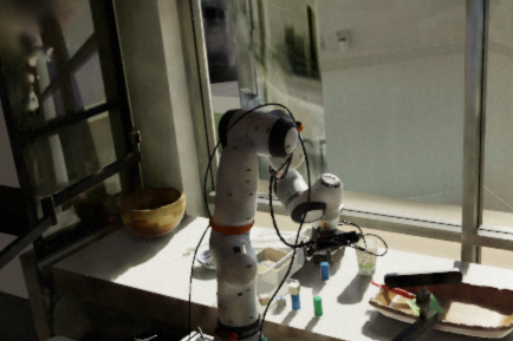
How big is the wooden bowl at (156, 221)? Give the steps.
Physical size ≈ 27.1 cm
Opposite edges: (120, 217), (184, 206)
Apparent size = √((184 - 120)² + (217 - 206)²) = 65 px
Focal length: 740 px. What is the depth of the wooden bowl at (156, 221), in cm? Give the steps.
Depth = focal length · physical size / apparent size = 740 · 27.1 / 65 = 308.5 cm
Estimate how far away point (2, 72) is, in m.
2.711
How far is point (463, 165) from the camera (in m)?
2.643
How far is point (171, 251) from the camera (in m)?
2.993
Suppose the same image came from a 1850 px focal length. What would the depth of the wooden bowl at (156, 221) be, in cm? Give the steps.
Depth = focal length · physical size / apparent size = 1850 · 27.1 / 65 = 771.3 cm
